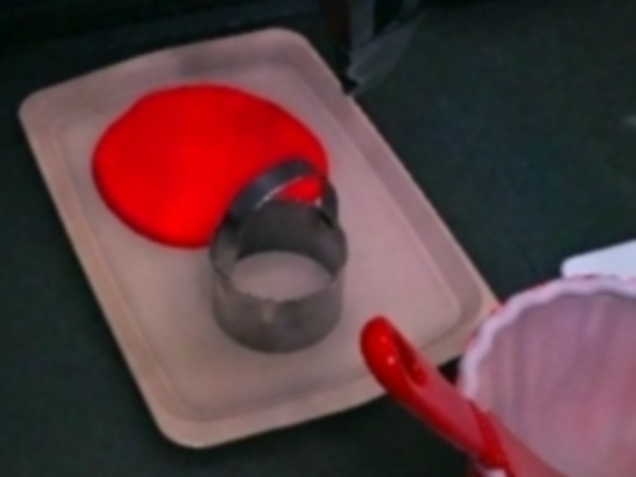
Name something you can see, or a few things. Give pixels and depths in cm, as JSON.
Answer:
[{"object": "steel biscuit cutter", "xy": [301, 220], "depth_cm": 50.8}, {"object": "red utensil", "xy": [455, 427], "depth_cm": 30.8}]

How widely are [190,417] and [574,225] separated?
197mm

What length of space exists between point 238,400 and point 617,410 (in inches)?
5.72

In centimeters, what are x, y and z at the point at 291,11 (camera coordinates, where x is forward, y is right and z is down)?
(64.4, -1.4, -12.1)

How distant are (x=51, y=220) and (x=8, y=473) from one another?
0.416 feet

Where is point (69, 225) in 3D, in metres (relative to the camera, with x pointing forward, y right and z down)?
(0.520, -0.106, -0.005)

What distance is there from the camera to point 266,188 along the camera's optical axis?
1.481 ft

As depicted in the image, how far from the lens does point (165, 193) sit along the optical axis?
1.760ft

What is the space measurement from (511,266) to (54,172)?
207 millimetres

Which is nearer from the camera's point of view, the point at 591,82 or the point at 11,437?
the point at 11,437

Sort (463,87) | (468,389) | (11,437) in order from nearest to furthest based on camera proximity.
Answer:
(468,389) < (11,437) < (463,87)

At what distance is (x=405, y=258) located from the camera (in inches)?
20.74

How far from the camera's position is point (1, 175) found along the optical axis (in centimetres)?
55.4

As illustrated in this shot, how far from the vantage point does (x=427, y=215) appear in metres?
0.53

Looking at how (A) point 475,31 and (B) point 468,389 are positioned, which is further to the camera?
(A) point 475,31

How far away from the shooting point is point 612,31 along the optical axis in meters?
0.64

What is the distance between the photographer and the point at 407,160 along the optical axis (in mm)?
571

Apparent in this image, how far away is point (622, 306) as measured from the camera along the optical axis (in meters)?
0.38
